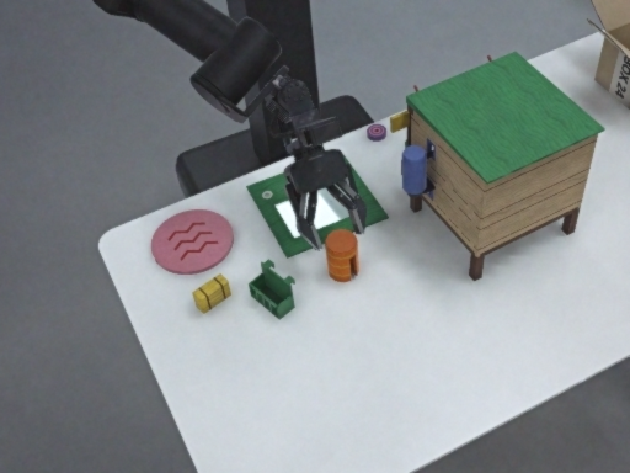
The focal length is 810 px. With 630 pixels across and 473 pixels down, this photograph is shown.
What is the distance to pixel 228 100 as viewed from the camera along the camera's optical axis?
1114 mm

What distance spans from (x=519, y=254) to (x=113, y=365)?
1.25m

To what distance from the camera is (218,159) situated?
2243 millimetres

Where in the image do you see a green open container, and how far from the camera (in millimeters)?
(276, 295), 1189 millimeters

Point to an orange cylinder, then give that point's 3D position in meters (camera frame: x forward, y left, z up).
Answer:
(338,250), at (1.151, -0.034, -0.020)

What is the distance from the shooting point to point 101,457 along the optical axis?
6.297 ft

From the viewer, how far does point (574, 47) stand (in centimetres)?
153.0

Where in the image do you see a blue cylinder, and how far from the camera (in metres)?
(416, 154), 1.114 metres

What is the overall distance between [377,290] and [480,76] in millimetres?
339

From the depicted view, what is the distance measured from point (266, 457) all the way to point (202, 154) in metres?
1.36

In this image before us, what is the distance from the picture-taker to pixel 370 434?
103.3 centimetres

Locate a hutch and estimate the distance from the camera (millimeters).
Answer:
(533,142), 1059 millimeters

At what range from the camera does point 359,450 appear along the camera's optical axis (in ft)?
3.35

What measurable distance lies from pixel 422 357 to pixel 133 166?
67.58 inches

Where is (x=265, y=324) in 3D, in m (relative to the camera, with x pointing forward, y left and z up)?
(1.160, 0.072, -0.126)

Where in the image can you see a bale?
(219,293)

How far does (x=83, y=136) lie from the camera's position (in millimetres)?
2730

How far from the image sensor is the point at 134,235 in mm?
1295

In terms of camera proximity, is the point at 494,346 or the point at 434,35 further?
the point at 434,35

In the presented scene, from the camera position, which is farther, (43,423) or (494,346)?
(43,423)

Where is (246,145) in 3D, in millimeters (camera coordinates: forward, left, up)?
(2271, 192, 254)

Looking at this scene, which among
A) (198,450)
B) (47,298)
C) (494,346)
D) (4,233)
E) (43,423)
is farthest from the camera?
(4,233)
